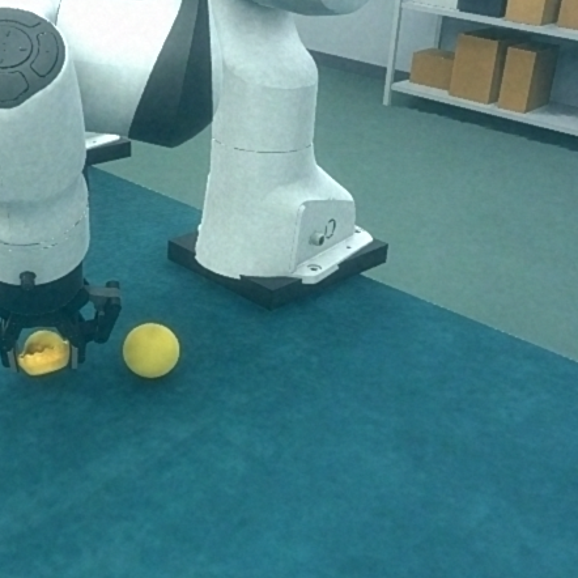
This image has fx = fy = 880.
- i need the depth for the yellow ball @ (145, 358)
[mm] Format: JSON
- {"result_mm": 776}
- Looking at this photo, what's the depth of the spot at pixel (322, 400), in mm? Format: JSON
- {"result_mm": 791}
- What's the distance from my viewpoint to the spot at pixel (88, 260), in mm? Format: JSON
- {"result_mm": 1021}
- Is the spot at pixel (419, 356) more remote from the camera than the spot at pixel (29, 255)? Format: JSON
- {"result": true}
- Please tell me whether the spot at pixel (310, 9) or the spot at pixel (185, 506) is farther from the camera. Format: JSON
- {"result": "spot at pixel (310, 9)"}
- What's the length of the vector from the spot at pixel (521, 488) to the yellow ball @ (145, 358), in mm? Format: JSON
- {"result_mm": 337}
